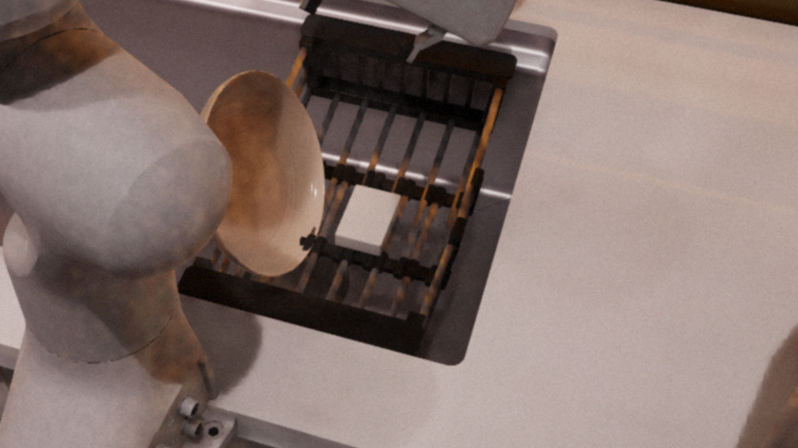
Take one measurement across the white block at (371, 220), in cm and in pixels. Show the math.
True size ≈ 4.8 cm
Edges: (344, 210), (391, 229)
Apparent size = √((391 − 344)² + (229 − 210)²) = 51 px
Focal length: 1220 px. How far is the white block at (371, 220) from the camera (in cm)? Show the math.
Depth = focal length × true size ÷ apparent size = 1220 × 4.8 ÷ 51 = 114.8 cm
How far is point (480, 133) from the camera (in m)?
1.25
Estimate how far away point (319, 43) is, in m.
1.25
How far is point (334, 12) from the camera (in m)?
1.27
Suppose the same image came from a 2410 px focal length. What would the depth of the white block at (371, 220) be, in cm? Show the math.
Depth = focal length × true size ÷ apparent size = 2410 × 4.8 ÷ 51 = 226.8 cm
